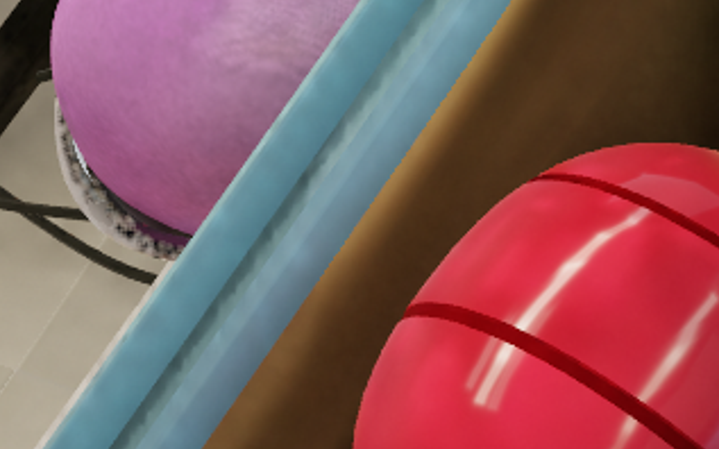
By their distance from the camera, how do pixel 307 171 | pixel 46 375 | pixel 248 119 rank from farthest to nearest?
pixel 46 375, pixel 248 119, pixel 307 171

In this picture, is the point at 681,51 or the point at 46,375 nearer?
the point at 681,51

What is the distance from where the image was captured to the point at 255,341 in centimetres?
29.3

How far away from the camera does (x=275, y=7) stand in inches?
15.43

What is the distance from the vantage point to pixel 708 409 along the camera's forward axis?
0.818 feet

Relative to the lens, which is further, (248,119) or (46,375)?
(46,375)

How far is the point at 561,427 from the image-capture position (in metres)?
0.25

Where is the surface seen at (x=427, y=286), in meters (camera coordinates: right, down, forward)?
(0.007, 0.006, 0.272)

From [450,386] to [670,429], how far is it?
0.02 m

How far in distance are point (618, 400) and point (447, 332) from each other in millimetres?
20

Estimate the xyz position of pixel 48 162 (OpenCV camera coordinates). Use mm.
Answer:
(-208, -42, 1758)

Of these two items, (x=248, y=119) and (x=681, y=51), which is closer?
(x=681, y=51)

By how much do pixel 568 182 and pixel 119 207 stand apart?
18.3cm

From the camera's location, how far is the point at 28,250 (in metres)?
1.71

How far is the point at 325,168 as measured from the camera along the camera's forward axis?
0.976ft

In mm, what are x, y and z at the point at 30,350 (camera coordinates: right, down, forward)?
(-206, 79, 1643)

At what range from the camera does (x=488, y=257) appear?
0.867 feet

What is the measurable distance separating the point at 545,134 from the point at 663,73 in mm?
18

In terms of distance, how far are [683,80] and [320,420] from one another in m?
0.06

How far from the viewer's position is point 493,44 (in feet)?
1.00

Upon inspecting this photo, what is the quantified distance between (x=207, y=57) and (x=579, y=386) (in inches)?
6.03

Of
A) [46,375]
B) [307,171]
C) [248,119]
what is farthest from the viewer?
[46,375]

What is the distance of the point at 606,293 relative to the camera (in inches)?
9.99
